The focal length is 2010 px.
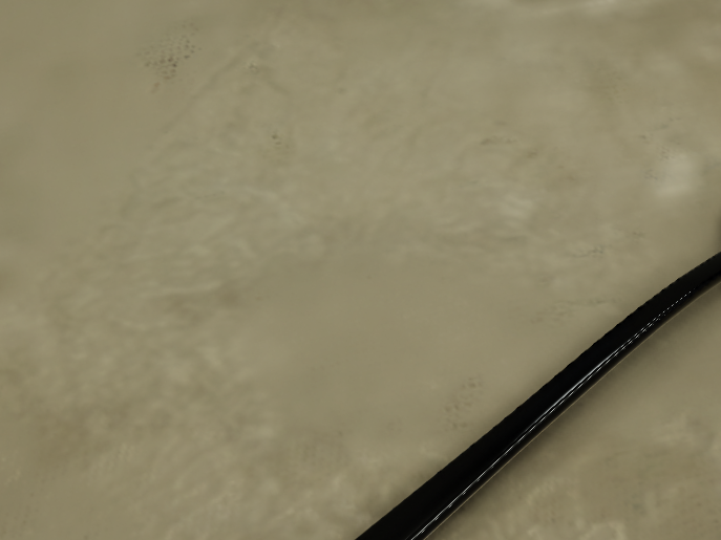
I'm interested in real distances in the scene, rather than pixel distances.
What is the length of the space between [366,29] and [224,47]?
2.8 cm

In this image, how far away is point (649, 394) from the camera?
325 millimetres

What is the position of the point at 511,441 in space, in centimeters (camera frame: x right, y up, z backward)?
(2.3, -2.6, -30.6)

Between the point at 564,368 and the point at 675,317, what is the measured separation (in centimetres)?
3.1

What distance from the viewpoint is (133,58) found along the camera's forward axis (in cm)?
38.4

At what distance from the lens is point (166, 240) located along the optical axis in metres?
0.348

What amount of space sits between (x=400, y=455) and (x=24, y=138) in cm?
10.0

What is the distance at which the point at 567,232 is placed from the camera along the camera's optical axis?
13.87 inches

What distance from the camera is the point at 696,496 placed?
30.9cm

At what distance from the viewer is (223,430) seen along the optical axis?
0.316 m

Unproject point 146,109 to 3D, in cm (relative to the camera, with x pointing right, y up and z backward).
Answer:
(-4.0, 3.0, -37.3)

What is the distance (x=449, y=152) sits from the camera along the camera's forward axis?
36.7cm

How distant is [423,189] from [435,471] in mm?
66

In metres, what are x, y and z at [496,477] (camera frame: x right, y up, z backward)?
(0.021, -0.032, -0.311)

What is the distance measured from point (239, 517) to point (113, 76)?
11.0cm

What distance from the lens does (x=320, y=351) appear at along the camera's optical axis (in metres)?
0.329

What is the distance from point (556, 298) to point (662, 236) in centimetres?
2.5

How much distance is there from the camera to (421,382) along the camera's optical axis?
0.325m

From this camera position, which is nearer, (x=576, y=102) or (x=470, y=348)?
(x=470, y=348)
